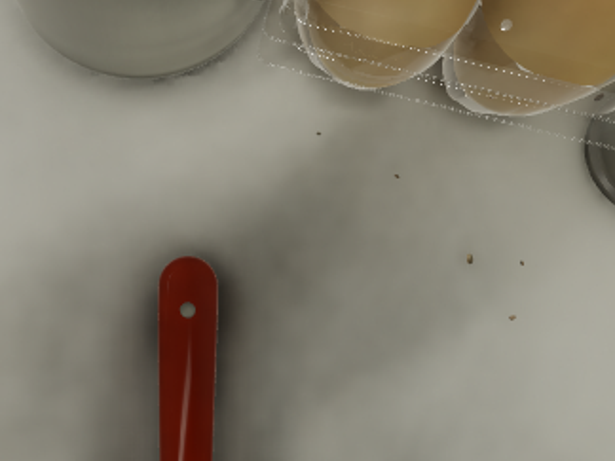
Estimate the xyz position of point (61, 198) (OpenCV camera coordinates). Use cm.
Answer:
(-8.1, -1.1, 14.8)

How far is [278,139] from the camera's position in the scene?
0.555 feet

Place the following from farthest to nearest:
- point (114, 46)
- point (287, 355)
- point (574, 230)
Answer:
point (574, 230), point (287, 355), point (114, 46)

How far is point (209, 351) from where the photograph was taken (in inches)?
5.49

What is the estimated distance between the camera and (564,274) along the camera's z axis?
0.184 metres

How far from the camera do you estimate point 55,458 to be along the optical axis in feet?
0.437

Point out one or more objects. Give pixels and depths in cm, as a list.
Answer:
- steel pot (198, 10): 13.2 cm

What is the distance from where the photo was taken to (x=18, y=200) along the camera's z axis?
144 mm

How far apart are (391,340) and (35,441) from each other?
11.6 cm

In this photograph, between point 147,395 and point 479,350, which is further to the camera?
point 479,350

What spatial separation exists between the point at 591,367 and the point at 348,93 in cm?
11.6

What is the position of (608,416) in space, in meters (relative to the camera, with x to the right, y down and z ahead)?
(0.089, 0.058, 0.178)

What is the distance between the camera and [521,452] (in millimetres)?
169

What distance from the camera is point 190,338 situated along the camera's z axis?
137 millimetres

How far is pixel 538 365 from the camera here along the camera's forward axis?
17.5cm

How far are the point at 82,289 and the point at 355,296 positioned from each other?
0.088 m

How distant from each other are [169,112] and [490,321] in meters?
0.125

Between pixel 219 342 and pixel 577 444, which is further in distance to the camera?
pixel 577 444
